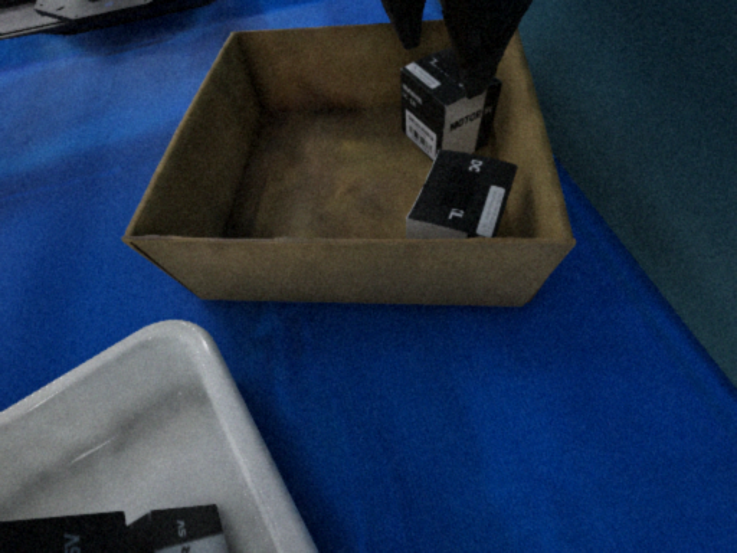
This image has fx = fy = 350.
What depth would a depth sensor at the camera report for point 544,478 in centimetres? Tell me briefly.
About 17.4 centimetres.

Could you tell me how far apart point 64,367 and point 360,2 really are in centimetres? Tell me briefly.
Close to 49.8 centimetres.

Is point 360,2 at less than 60 centimetres from the camera?
yes

For this image, determine the depth of point 154,212. Measure in centimetres. Answer in a sentence.
Point 154,212 sits about 20.0 centimetres away.

Find the real distance, not the image one, between point 544,478 and point 576,281. Measure in centimetres. Tell me briefly.
Estimated: 11.9 centimetres.

Estimate how far from the lens point 609,136 is. Measure in centimetres. Tell me briefly.
Close to 23.5 centimetres.

